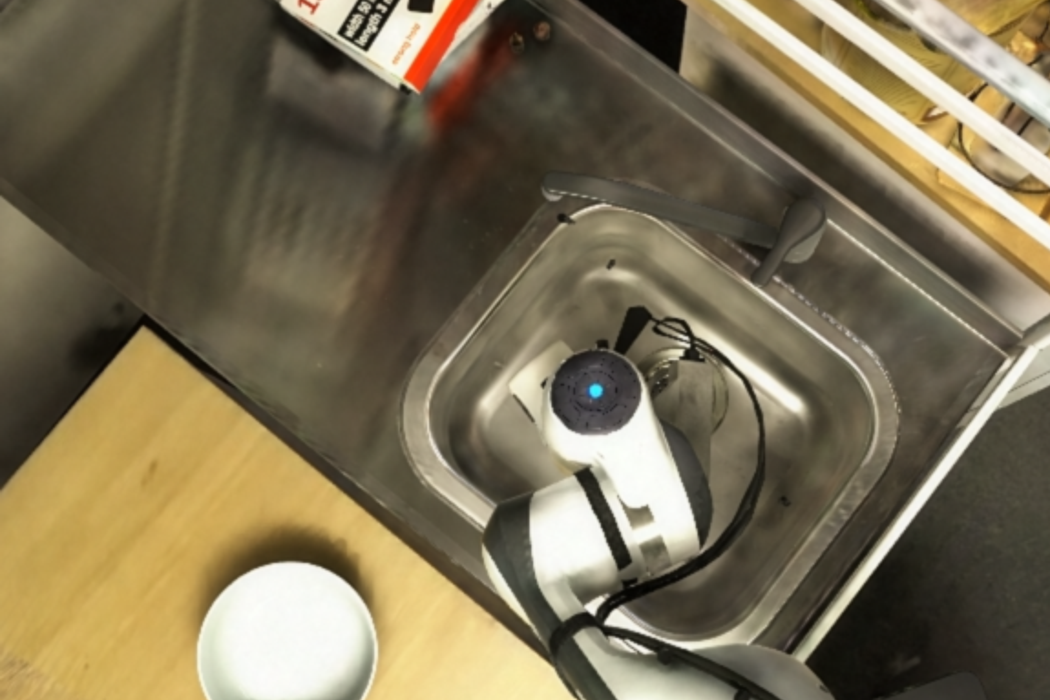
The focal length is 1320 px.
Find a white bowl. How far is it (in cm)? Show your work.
Position in the image: (293, 646)
Edges: (197, 653), (378, 653)
Apparent span = 378 - 197 = 181 px
Real span ≈ 17.5 cm
Distance = focal length · real span / apparent span = 1320 · 17.5 / 181 = 127.6 cm
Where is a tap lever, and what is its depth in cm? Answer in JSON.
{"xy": [797, 223], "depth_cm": 131.0}
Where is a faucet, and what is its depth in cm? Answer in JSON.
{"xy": [550, 190], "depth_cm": 128.5}
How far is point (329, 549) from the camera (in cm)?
136.9
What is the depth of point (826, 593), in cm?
135.9
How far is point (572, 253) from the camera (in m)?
1.519
